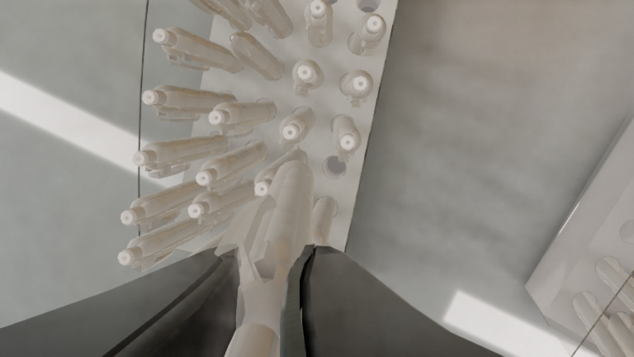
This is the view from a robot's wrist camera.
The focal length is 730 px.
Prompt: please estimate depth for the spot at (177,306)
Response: Around 0.045m

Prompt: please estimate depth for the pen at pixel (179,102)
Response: Around 0.233m

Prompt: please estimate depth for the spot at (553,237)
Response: Around 0.350m

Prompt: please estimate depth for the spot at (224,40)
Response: Around 0.310m

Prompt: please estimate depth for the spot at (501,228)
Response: Around 0.351m

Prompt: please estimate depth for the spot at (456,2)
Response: Around 0.346m

